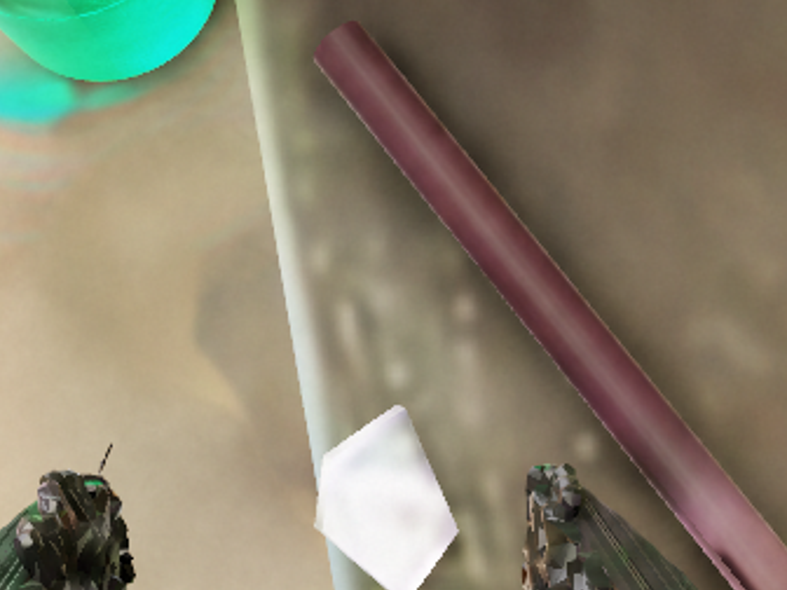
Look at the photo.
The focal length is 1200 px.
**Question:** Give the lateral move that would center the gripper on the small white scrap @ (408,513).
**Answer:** Right 1.1 cm

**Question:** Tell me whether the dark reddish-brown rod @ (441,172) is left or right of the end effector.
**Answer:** Right

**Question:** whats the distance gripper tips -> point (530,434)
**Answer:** ~5.7 cm

